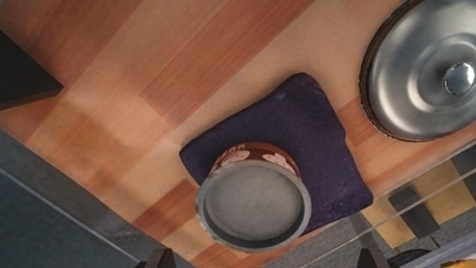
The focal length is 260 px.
Input: what's the side-to-side gap from the fingers to the dark purple cloth at pixel column 309, row 146
Tell me briefly.
Output: Approximately 0.028 m right.
Input: is the silver pot lid at pixel column 461, row 69 more right than the gripper fingers
Output: yes
Input: up or down in the cam view to aim at the silver pot lid at pixel column 461, row 69
Tell me briefly.
Output: Up, in the camera frame.
Input: which way to nudge the arm for the spot at column 450, row 45, left or right
Tell me briefly.
Output: right
Input: What is the separation between the fingertips and the spot at column 350, row 72? Tell me briefly.
Output: About 0.112 m straight-line.
